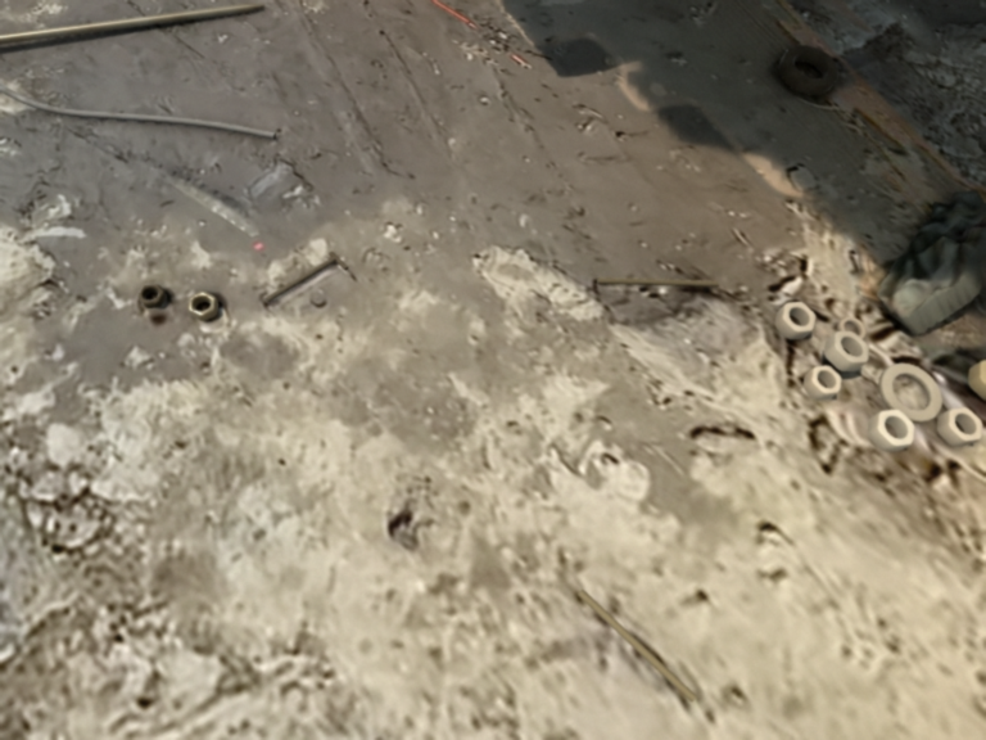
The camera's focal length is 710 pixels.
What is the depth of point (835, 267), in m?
0.582
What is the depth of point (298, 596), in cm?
42.3
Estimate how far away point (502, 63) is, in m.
0.633
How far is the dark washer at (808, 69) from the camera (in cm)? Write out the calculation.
Actual size ≈ 5.3 cm
Edge pixels: (784, 54), (832, 85)
Apparent size = sqrt((832 - 784)^2 + (85 - 54)^2) = 57 px
Distance = focal length * actual size / apparent size = 710 * 5.3 / 57 = 66.0 cm
